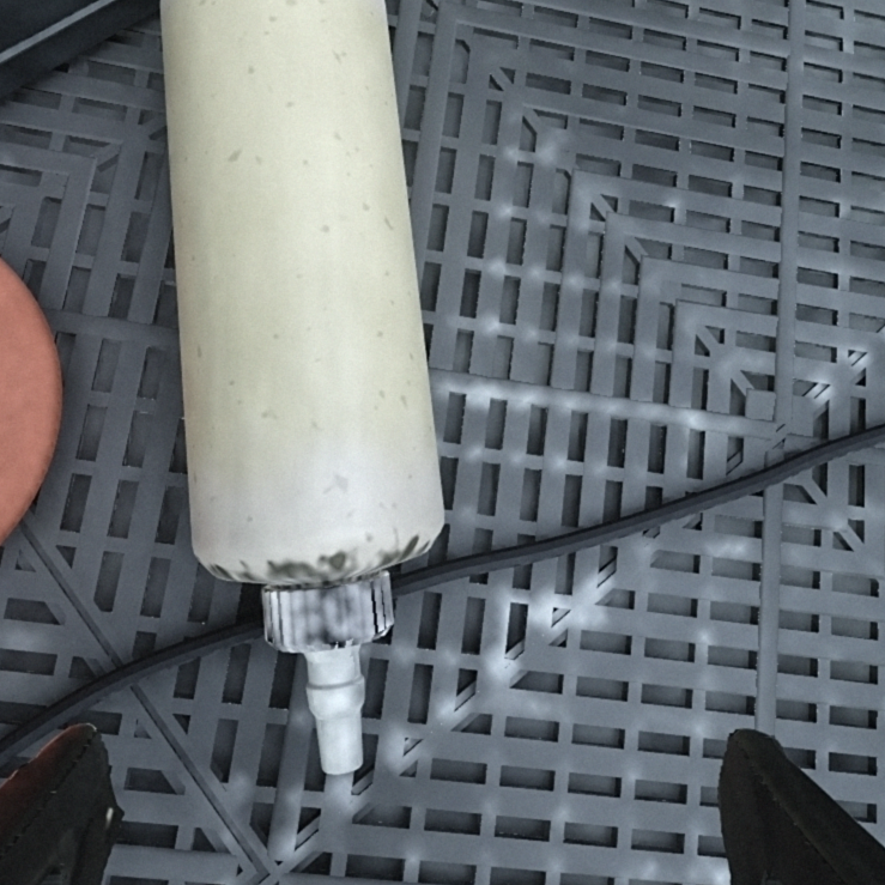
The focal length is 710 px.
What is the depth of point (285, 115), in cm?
16.0
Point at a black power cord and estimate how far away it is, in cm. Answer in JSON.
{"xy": [573, 545], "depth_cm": 20.7}
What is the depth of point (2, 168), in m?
0.216
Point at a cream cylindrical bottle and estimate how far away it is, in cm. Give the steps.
Pixel: (309, 302)
Opposite edges: (177, 297), (417, 283)
Apparent size = sqrt((417 - 177)**2 + (297 - 283)**2) = 240 px
Actual size ~ 5.7 cm
Distance from the camera = focal length * actual size / apparent size = 710 * 5.7 / 240 = 16.9 cm
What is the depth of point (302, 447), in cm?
14.8
